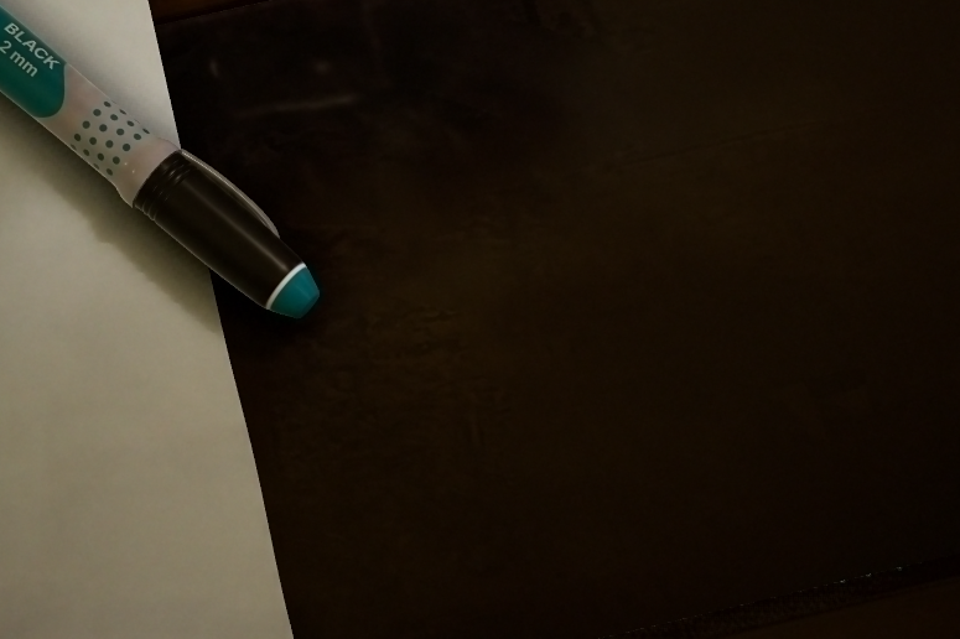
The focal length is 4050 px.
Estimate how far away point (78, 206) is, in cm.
105.1
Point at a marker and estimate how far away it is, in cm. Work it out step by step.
Pixel: (115, 134)
Endpoints: (11, 100), (53, 50)
Span in the image = √((53 − 11)² + (100 − 50)²) = 65 px
Actual span ≈ 1.7 cm
Depth = focal length × actual span / span in the image = 4050 × 1.7 / 65 = 105.9 cm
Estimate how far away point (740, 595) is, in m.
1.028
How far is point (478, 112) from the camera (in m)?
1.063
